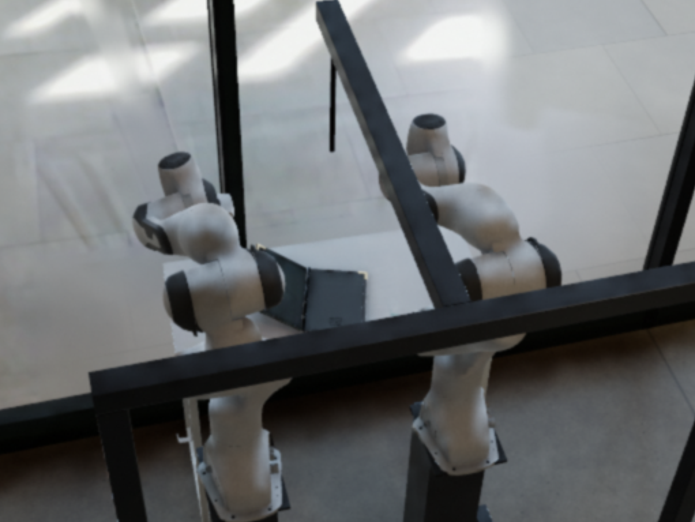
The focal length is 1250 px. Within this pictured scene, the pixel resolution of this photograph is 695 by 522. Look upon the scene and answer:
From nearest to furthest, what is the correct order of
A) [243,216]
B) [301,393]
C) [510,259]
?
[510,259]
[243,216]
[301,393]

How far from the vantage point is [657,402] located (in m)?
3.91

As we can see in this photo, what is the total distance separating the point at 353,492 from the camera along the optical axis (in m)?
3.66

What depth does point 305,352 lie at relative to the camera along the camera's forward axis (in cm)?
158.3

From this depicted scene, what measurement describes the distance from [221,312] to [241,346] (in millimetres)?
655

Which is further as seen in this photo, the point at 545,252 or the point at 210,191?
the point at 210,191

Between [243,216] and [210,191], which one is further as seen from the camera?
[243,216]

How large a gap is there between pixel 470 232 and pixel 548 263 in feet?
0.52

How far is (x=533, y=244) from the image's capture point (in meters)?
2.34

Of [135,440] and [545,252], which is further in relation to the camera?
[135,440]

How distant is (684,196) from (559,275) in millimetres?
1525

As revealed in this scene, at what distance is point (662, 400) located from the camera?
3.92 m

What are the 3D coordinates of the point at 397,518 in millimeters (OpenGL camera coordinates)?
(143, -743, -3603)

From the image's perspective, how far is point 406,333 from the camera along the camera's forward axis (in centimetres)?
160.9

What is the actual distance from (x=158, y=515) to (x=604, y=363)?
1489mm

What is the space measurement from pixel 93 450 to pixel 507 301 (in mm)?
2368

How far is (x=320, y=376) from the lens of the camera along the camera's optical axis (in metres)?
3.87

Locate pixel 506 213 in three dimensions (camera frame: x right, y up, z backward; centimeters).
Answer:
(29.7, 8.9, -233.0)

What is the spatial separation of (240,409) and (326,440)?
4.050 feet

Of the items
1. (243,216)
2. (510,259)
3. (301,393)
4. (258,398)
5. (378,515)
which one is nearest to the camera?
(510,259)

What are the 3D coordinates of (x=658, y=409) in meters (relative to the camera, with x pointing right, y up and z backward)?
(0.978, -0.467, -3.895)

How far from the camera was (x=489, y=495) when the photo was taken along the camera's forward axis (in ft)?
12.02

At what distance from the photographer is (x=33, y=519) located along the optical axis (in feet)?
11.75
